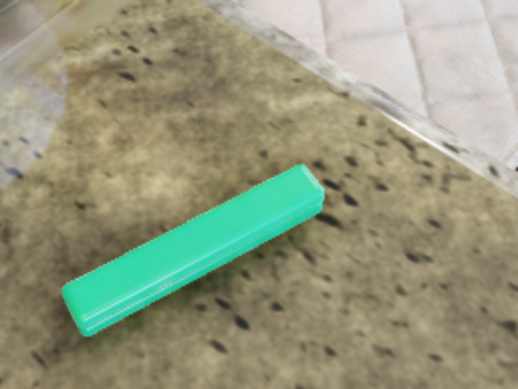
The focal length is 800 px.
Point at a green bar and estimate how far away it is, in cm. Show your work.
Location: (212, 238)
Edges: (70, 314), (318, 183)
Span in the image = sqrt((318 - 70)^2 + (314 - 183)^2) = 280 px
Real span ≈ 7.4 cm
Distance from the camera = focal length * real span / span in the image = 800 * 7.4 / 280 = 21.1 cm
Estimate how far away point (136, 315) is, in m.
0.209
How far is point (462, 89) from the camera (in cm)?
44.4
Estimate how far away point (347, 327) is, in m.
0.203
